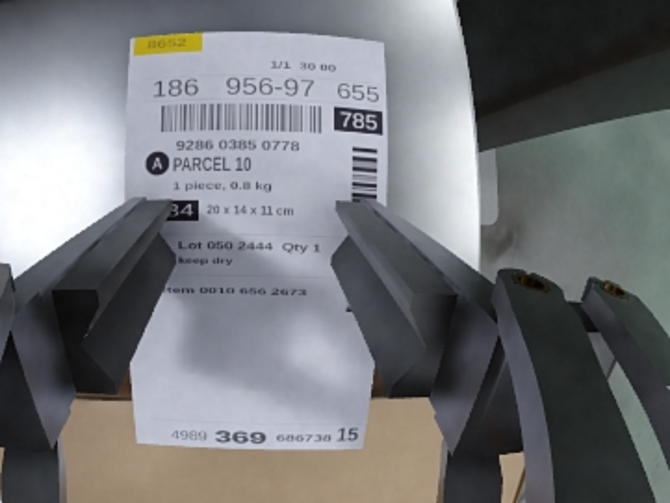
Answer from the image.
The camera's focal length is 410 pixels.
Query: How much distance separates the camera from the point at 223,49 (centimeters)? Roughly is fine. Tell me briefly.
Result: Somewhere near 11 centimetres.
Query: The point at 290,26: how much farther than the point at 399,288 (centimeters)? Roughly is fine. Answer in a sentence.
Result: The gap is 5 centimetres.
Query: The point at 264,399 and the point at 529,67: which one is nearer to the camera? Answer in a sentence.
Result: The point at 264,399 sits closer.
